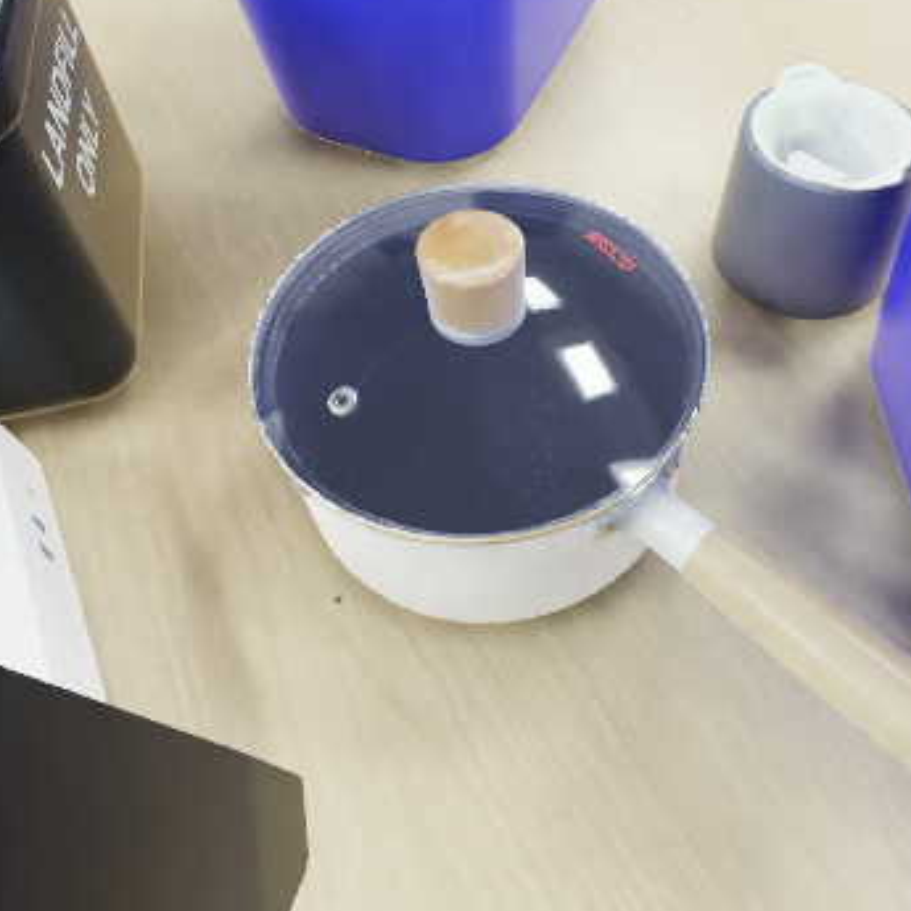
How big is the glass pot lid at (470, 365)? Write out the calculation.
True size ≈ 16.8 cm
Edge pixels: (248, 365), (709, 365)
Apparent size = 709 - 248 = 461 px
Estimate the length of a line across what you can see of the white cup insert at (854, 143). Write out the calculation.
True size ≈ 7.6 cm
Edge pixels: (760, 101), (906, 166)
Apparent size = √((906 - 760)² + (166 - 101)²) = 160 px
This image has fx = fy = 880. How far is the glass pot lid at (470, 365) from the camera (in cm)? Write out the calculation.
Depth = focal length · true size / apparent size = 880 · 16.8 / 461 = 32.1 cm
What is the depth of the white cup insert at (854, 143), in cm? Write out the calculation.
Depth = focal length · true size / apparent size = 880 · 7.6 / 160 = 41.8 cm
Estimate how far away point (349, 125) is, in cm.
50.0
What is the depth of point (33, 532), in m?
0.33
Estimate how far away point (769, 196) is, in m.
0.40
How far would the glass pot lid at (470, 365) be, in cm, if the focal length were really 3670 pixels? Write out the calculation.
Depth = focal length · true size / apparent size = 3670 · 16.8 / 461 = 133.7 cm
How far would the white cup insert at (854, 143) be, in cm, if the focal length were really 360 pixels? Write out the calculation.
Depth = focal length · true size / apparent size = 360 · 7.6 / 160 = 17.1 cm
